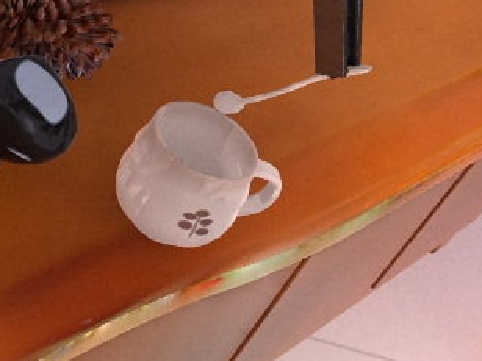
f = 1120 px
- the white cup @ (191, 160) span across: 10.1 cm.
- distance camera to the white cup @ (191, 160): 81.4 cm.
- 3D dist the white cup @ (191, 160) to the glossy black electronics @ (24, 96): 15.2 cm.
